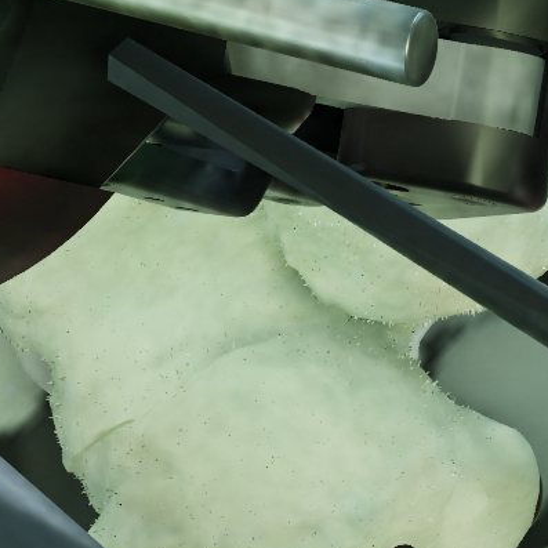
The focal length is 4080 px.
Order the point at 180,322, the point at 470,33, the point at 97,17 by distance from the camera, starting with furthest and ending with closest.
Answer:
the point at 180,322, the point at 470,33, the point at 97,17

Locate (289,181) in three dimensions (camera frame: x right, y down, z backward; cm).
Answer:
(0.1, -0.9, -39.5)

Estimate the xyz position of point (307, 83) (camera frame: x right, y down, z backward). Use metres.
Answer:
(0.004, -0.022, -0.464)

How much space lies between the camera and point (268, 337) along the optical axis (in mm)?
693

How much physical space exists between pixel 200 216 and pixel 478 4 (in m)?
0.232

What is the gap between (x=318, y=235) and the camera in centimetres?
68.3

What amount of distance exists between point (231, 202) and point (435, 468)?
199mm

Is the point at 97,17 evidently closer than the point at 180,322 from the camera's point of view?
Yes

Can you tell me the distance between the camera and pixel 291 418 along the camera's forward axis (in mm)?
687

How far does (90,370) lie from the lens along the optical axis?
69.7 centimetres

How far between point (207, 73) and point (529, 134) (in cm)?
4.1

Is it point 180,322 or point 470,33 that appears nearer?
point 470,33

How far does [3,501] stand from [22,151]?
1.89 inches

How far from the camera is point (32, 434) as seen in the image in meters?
0.770

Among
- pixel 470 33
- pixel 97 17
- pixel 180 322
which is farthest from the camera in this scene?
pixel 180 322

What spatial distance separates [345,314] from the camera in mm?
705

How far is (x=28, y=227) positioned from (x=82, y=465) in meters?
0.268

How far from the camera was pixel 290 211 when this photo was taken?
68.3cm

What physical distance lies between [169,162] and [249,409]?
0.672 feet

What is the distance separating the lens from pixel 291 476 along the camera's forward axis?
68.7 cm

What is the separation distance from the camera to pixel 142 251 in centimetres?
69.7

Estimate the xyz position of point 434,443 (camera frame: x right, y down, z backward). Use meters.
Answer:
(0.027, 0.029, -0.694)
